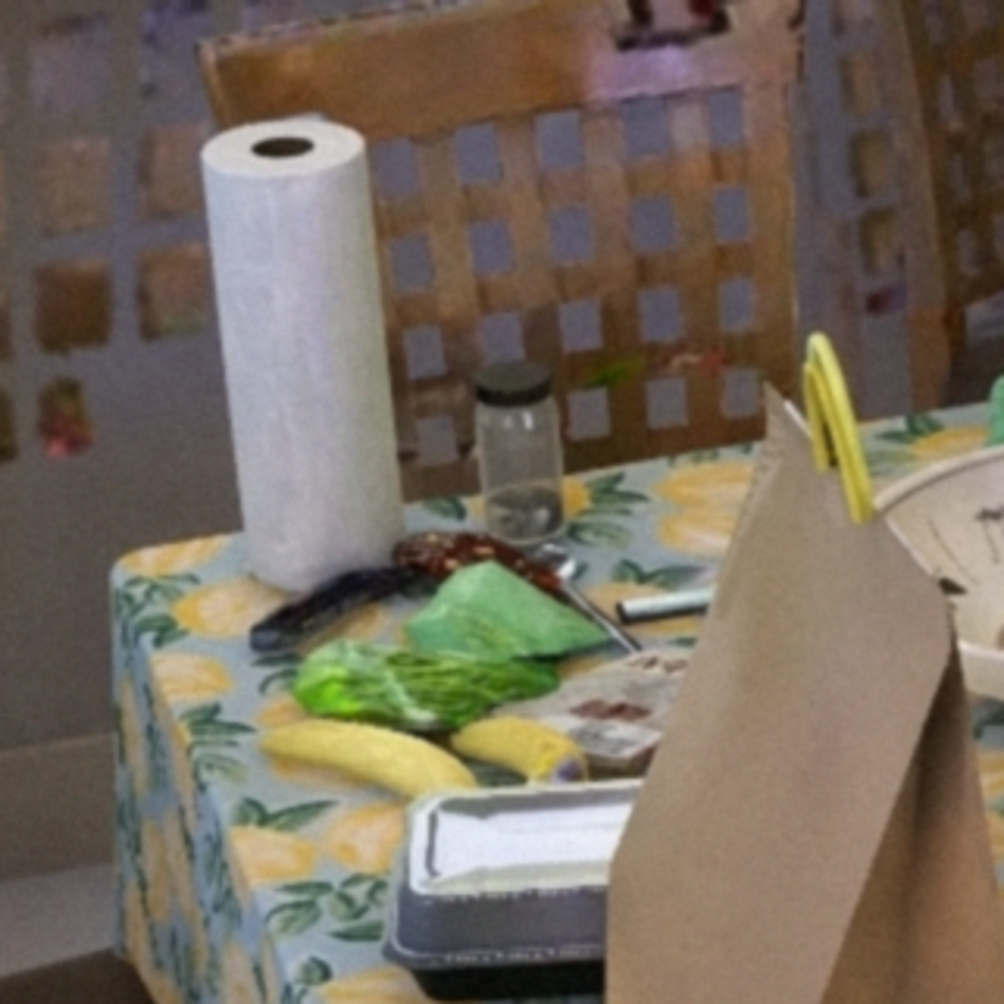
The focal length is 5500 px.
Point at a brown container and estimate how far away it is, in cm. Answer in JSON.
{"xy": [777, 792], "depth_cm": 270.9}
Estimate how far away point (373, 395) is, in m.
3.417
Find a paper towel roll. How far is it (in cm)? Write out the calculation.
Position in the image: (308, 483)
Edges: (225, 360), (383, 342)
Size in the image = √((383 - 225)² + (360 - 342)²) = 159 px
Real size ≈ 9.9 cm
Distance = focal length · real size / size in the image = 5500 · 9.9 / 159 = 342.5 cm
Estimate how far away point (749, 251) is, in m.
3.896
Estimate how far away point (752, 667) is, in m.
2.764
